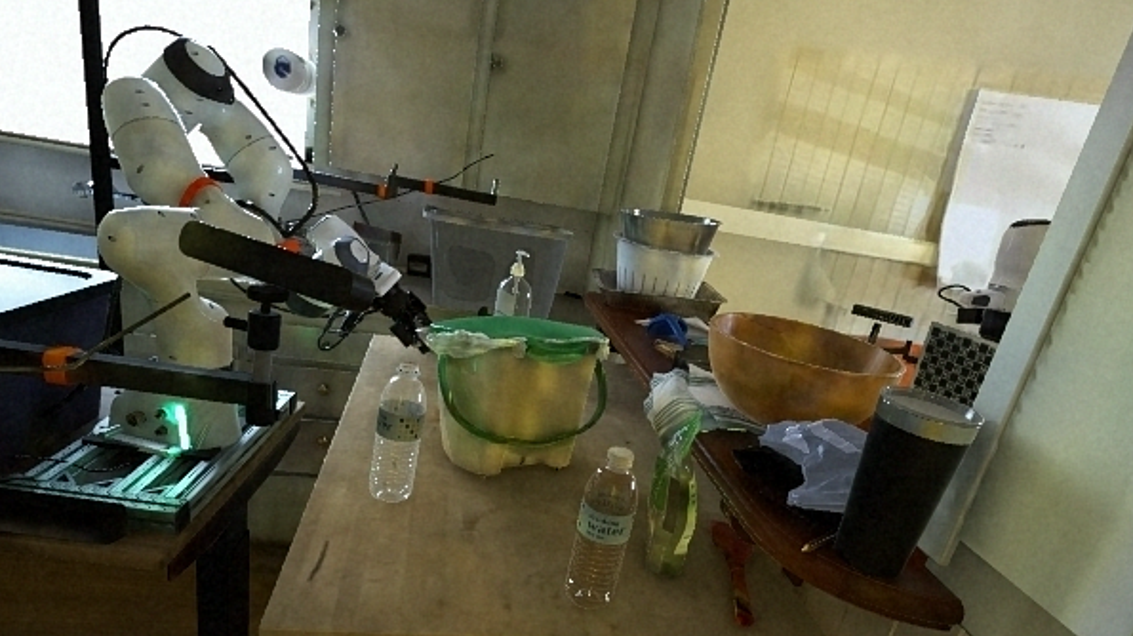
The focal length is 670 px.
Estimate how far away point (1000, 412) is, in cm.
63.0
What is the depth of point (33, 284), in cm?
112.7
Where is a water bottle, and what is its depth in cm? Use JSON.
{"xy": [585, 570], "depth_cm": 76.5}
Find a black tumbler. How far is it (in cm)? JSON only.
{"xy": [907, 486], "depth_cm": 63.0}
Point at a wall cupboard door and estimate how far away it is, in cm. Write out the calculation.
Position in the image: (551, 111)
Opposite edges: (497, 13), (629, 35)
Apparent size = sqrt((629 - 497)^2 + (35 - 13)^2) = 134 px
True size ≈ 38.3 cm
Depth = focal length * true size / apparent size = 670 * 38.3 / 134 = 191.5 cm
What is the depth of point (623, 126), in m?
2.03
